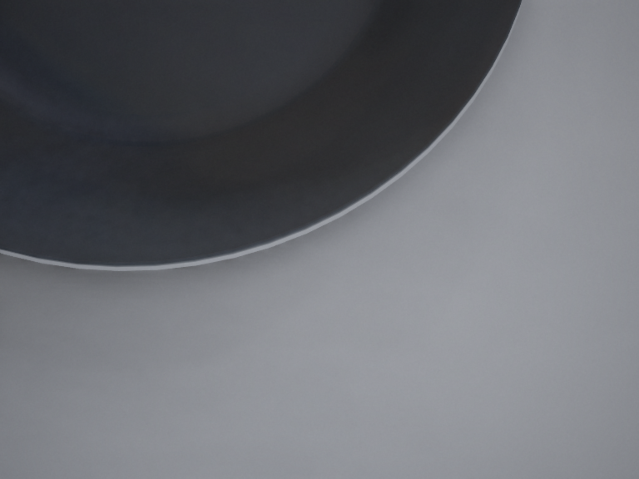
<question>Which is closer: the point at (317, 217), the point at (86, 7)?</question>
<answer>The point at (317, 217), it seems.</answer>
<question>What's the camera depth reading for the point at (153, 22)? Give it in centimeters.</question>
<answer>Approximately 20.8 cm.</answer>
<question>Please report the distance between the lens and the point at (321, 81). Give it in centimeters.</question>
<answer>The point at (321, 81) sits about 20.4 cm away.</answer>
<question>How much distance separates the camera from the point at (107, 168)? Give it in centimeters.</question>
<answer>I'd estimate 19.2 cm.</answer>
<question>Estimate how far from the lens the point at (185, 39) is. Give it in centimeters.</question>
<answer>It's 20.7 cm away.</answer>
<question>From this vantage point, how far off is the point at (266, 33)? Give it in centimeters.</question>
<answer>Roughly 20.8 cm from the viewpoint.</answer>
